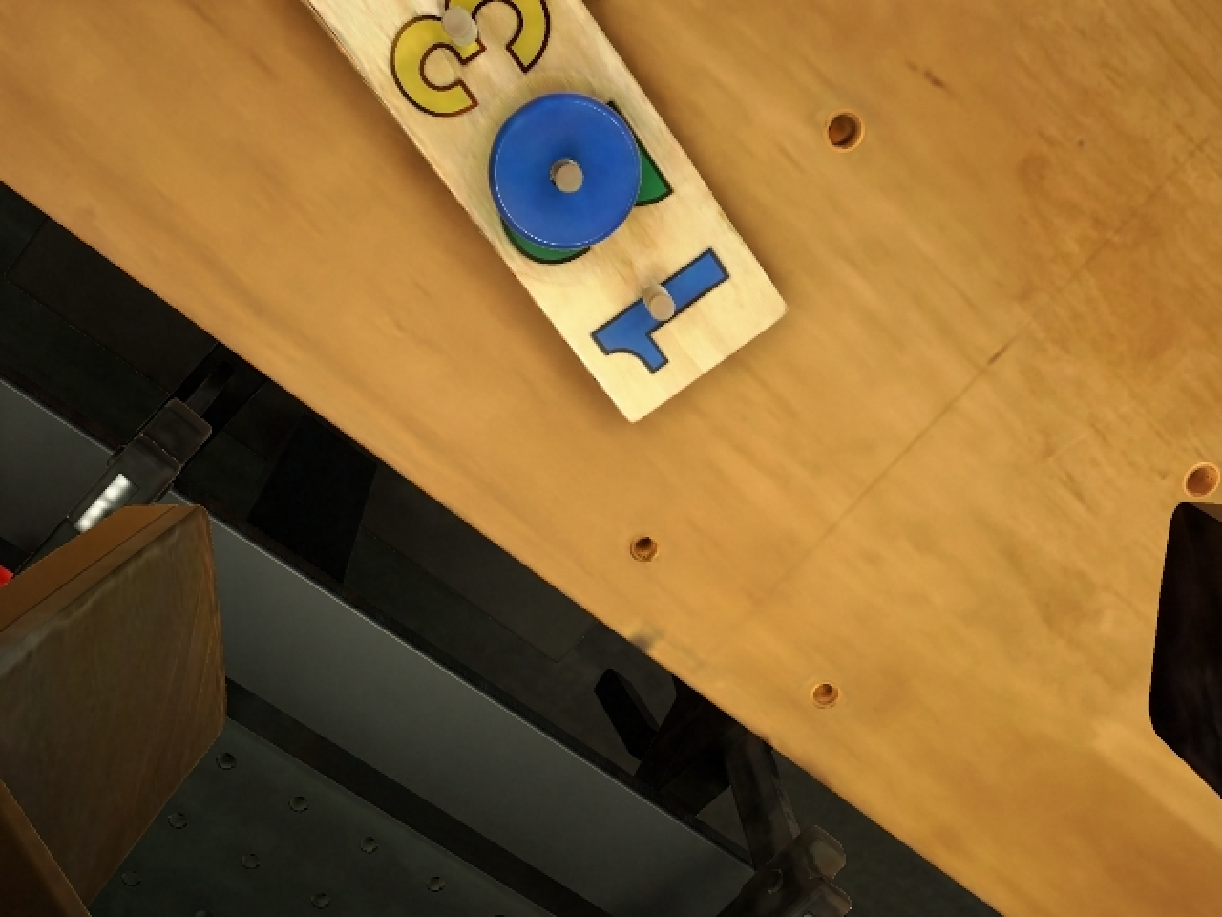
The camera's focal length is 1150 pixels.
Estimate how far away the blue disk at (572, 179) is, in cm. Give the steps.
Real span ≈ 3.8 cm
Edge pixels: (509, 116), (620, 227)
Span in the image = √((620 − 509)² + (227 − 116)²) = 157 px
Distance = focal length × real span / span in the image = 1150 × 3.8 / 157 = 27.8 cm
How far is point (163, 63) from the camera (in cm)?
28.7
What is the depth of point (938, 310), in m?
0.33
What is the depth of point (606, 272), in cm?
30.3
